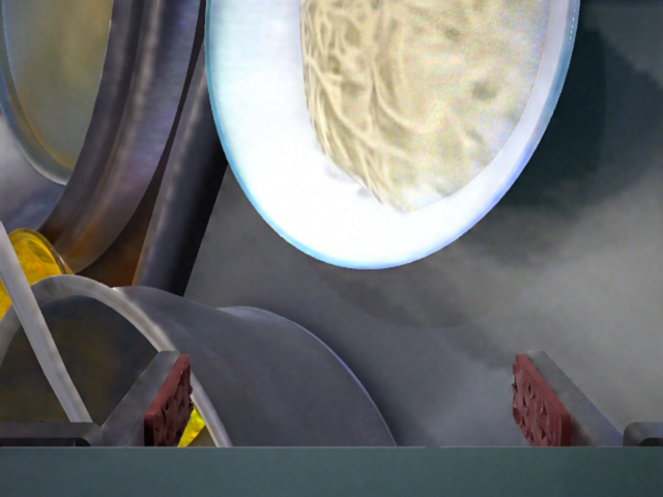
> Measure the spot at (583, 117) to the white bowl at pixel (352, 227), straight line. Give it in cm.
12.7 cm
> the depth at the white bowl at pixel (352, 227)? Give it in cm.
41.9 cm
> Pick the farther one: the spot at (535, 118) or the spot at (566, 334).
the spot at (566, 334)
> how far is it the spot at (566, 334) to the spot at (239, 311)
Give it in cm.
23.6 cm
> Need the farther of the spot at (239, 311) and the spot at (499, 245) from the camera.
the spot at (239, 311)
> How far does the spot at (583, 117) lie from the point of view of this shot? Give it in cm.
38.7 cm
